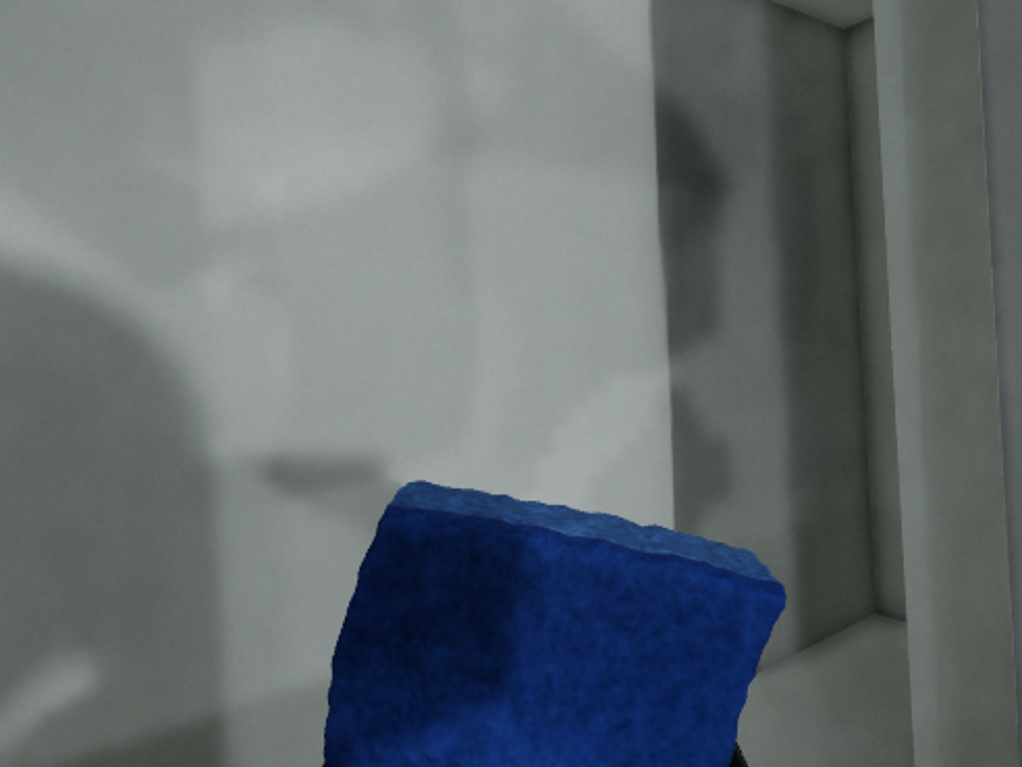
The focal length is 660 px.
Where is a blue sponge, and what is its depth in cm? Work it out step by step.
Position in the image: (557, 645)
Edges: (336, 645), (739, 717)
Size in pixels = √((739 - 336)² + (717 - 645)²) = 409 px
True size ≈ 6.5 cm
Depth = focal length · true size / size in pixels = 660 · 6.5 / 409 = 10.5 cm
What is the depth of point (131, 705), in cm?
20.5
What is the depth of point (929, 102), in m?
0.214
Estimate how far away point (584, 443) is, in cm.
30.8
